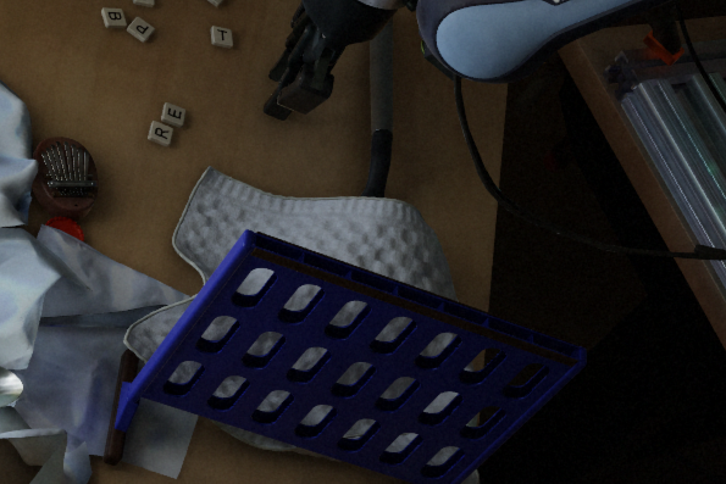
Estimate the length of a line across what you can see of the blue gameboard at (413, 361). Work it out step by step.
True size: about 29.1 cm
Opposite edges: (160, 346), (579, 371)
Size in the image = sqrt((579 - 160)^2 + (371 - 346)^2) = 420 px
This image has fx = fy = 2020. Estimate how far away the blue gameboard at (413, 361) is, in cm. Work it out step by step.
Distance from the camera = focal length * true size / size in the image = 2020 * 29.1 / 420 = 140.0 cm
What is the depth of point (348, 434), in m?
1.565
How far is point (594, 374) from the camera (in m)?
2.051
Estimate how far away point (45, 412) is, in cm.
144.3
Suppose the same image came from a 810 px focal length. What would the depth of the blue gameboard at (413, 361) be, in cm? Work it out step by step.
Distance from the camera = focal length * true size / size in the image = 810 * 29.1 / 420 = 56.1 cm
